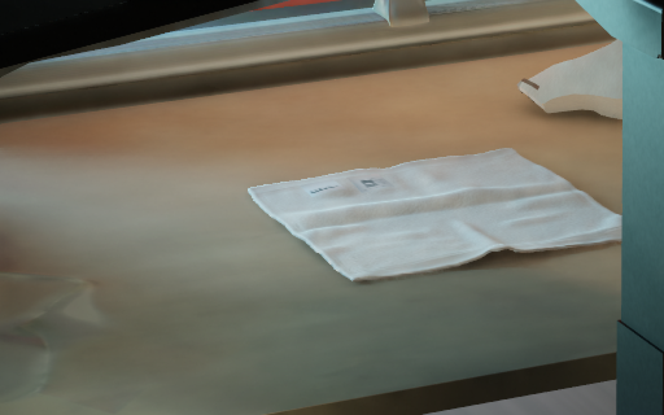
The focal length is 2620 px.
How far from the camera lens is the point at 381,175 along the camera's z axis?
8.872 ft

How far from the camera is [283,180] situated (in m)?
2.710

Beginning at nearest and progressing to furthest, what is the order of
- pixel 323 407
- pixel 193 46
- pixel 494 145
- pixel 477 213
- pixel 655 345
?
pixel 655 345 < pixel 323 407 < pixel 477 213 < pixel 494 145 < pixel 193 46

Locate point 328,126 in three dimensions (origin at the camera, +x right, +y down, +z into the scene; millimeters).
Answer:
(-4, -89, 2889)

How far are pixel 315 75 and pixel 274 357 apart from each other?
2.879 feet

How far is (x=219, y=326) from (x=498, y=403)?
1.747 meters

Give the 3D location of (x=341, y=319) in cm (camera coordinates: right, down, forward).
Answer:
(0.9, 10.0, 232.8)

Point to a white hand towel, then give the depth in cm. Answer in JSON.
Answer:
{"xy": [361, 221], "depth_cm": 257.2}

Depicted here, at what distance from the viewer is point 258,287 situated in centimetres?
241.3

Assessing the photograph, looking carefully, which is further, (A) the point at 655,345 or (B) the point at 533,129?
(B) the point at 533,129

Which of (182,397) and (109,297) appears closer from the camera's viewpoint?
(182,397)

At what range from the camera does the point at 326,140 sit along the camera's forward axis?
2.839 m

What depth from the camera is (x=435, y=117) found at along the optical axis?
2910 mm

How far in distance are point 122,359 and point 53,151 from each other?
0.622 metres

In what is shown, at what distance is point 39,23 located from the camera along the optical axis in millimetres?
1842

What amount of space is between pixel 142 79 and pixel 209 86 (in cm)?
8.4

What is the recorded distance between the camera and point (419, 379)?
2.192 metres

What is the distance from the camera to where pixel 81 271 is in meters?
2.466
